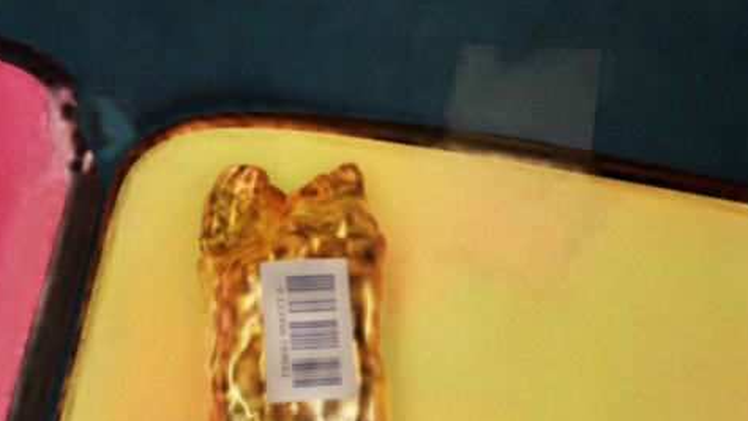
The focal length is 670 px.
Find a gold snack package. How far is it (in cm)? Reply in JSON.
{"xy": [286, 404], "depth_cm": 18.4}
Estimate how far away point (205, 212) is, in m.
0.22
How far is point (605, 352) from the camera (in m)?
0.23
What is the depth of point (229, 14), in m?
0.25
